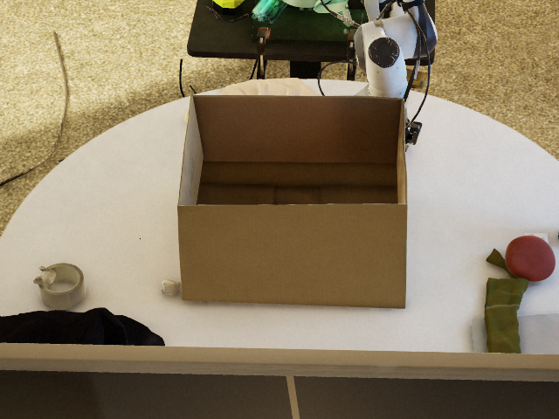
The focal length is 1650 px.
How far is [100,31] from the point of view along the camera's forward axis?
5398 millimetres

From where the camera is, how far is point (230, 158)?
365.8 centimetres

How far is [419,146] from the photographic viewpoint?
3822mm

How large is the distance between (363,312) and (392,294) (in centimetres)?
7.2

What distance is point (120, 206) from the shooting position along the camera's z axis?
145.14 inches

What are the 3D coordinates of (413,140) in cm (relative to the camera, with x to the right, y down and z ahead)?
(30.5, -15.6, 374.6)

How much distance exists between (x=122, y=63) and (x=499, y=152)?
5.951 ft

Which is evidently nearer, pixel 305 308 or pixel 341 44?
pixel 305 308

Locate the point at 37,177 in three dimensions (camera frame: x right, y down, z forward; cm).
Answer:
(-71.3, -9.4, 486.5)

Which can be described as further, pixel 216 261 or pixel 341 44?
pixel 341 44

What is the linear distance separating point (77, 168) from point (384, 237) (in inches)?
32.68

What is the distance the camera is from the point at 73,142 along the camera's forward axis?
4.98 metres

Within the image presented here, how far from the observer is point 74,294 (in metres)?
3.43

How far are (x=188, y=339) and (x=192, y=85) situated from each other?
1.91m

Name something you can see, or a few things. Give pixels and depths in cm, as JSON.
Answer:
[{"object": "green cloth", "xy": [507, 290], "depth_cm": 343.9}, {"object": "brown cardboard box", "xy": [324, 163], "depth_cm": 366.8}]

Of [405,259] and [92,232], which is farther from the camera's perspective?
[92,232]

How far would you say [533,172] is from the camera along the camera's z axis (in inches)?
147.51

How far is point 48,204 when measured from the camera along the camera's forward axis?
3695 mm
